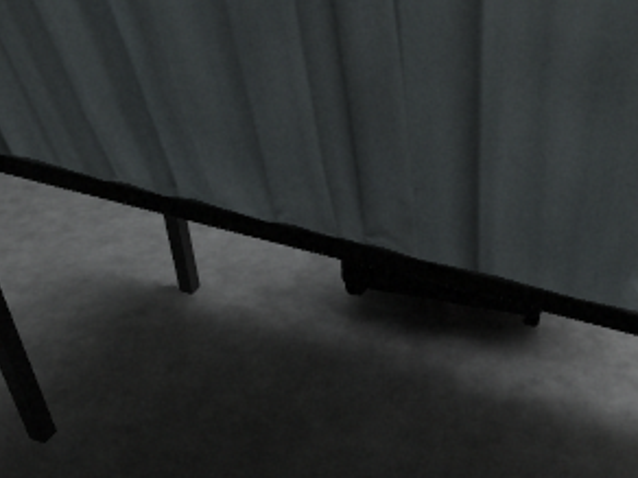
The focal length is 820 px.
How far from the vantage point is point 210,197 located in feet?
4.237

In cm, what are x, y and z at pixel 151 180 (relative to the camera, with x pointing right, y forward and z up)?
(-23.3, 131.5, 8.5)

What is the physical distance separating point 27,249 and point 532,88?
202.6 centimetres

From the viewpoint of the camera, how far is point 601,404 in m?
1.941

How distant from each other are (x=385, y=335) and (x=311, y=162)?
115.6 cm

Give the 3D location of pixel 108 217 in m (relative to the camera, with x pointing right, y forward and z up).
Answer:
(-0.610, 2.738, 0.062)

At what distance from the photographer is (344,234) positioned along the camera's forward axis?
1.210m

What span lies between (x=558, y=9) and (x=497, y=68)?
0.350ft

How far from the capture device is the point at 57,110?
1299mm

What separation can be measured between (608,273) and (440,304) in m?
1.291

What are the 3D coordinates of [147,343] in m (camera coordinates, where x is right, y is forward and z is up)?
(-0.416, 2.256, -0.271)

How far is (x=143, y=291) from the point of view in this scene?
2432mm

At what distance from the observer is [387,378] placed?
208.1cm

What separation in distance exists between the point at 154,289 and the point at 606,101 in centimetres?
177.9

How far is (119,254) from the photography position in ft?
8.460

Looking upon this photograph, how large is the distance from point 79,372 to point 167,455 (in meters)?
0.371

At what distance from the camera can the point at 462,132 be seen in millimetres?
975

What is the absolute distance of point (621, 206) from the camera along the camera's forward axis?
93.2 cm
